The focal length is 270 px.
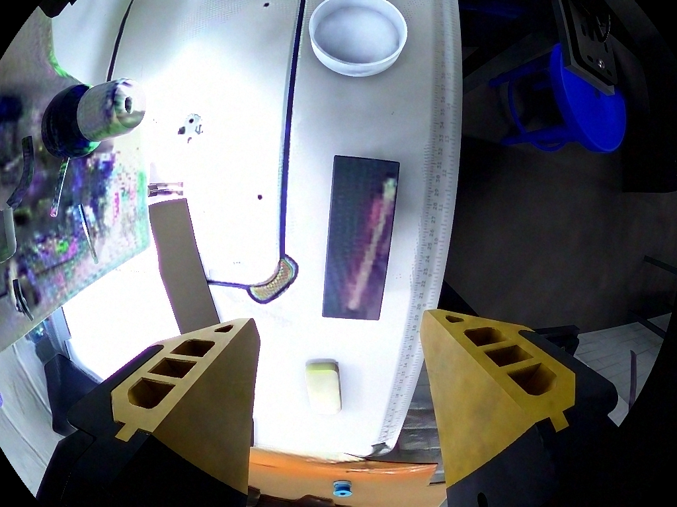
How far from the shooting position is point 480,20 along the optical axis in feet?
1.742

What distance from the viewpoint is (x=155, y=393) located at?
51 millimetres

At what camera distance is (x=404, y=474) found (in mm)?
252

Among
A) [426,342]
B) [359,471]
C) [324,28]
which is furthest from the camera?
[359,471]

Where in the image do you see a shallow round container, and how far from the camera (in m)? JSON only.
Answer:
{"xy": [336, 24], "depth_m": 0.144}

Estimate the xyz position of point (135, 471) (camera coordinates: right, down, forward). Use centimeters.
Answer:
(-3.3, 3.6, 2.4)

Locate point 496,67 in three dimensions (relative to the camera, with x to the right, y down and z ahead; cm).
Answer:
(26.5, -31.3, 32.1)

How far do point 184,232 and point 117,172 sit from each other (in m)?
0.101

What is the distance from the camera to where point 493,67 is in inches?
12.75

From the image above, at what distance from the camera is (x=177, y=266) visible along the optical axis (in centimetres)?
19.2

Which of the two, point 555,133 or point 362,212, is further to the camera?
point 555,133

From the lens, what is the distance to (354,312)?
163mm

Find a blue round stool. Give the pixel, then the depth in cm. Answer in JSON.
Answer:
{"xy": [586, 123], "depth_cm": 44.3}

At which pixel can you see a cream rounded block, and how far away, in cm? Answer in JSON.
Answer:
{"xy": [323, 378], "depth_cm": 20.9}

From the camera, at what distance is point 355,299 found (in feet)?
0.528

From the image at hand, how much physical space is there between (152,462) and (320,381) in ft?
0.640

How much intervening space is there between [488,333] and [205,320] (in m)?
0.210

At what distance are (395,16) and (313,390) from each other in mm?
302

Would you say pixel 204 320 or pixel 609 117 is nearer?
pixel 204 320

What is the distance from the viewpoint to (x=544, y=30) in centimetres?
17.5
